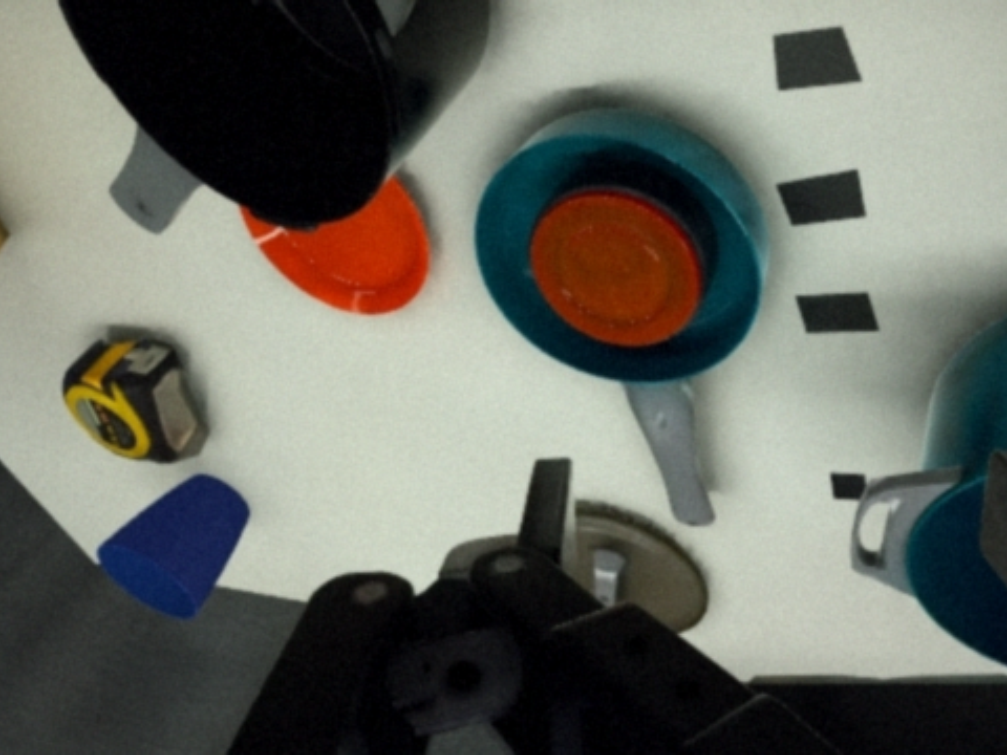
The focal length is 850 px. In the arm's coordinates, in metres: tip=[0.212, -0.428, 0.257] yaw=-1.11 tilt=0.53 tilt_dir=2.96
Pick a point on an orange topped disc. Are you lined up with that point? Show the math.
Orange topped disc: pixel (638, 256)
Where the gripper would land: (861, 135)
Error right in the image ≈ -0.069 m
Error up in the image ≈ -0.045 m
Image right, in the arm's axes = (cos(yaw), sin(yaw)) = (cos(-1.11), sin(-1.11)) = (0.445, -0.896)
Image up, in the arm's axes = (-sin(yaw), cos(yaw)) = (0.896, 0.445)
Move = error right × image right + error up × image up = -0.069 × (0.445, -0.896) + (-0.045) × (0.896, 0.445) = (-0.071, 0.042) m
Target = tip + move = (0.212, -0.428) + (-0.071, 0.042) = (0.141, -0.386) m
Distance to move = √((-0.071)² + 0.042²) = 0.082 m
Lined up (within 0.02 m)? 0.082 ≥ 0.02, so no
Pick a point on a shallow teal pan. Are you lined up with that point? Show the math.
Shallow teal pan: pixel (668, 430)
Where the gripper would land: (861, 135)
Error right in the image ≈ -0.056 m
Error up in the image ≈ -0.136 m
Image right, in the arm's axes = (cos(yaw), sin(yaw)) = (cos(-1.11), sin(-1.11)) = (0.445, -0.896)
Image up, in the arm's axes = (-sin(yaw), cos(yaw)) = (0.896, 0.445)
Move = error right × image right + error up × image up = -0.056 × (0.445, -0.896) + (-0.136) × (0.896, 0.445) = (-0.147, -0.010) m
Target = tip + move = (0.212, -0.428) + (-0.147, -0.010) = (0.065, -0.438) m
Distance to move = √((-0.147)² + (-0.010)²) = 0.147 m
Lined up (within 0.02 m)? 0.147 ≥ 0.02, so no
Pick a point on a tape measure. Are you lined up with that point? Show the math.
Tape measure: pixel (126, 399)
Where the gripper would land: (861, 135)
Error right in the image ≈ -0.373 m
Error up in the image ≈ -0.187 m
Image right, in the arm's axes = (cos(yaw), sin(yaw)) = (cos(-1.11), sin(-1.11)) = (0.445, -0.896)
Image up, in the arm's axes = (-sin(yaw), cos(yaw)) = (0.896, 0.445)
Move = error right × image right + error up × image up = -0.373 × (0.445, -0.896) + (-0.187) × (0.896, 0.445) = (-0.334, 0.251) m
Target = tip + move = (0.212, -0.428) + (-0.334, 0.251) = (-0.122, -0.177) m
Distance to move = √((-0.334)² + 0.251²) = 0.418 m
Lined up (within 0.02 m)? 0.418 ≥ 0.02, so no
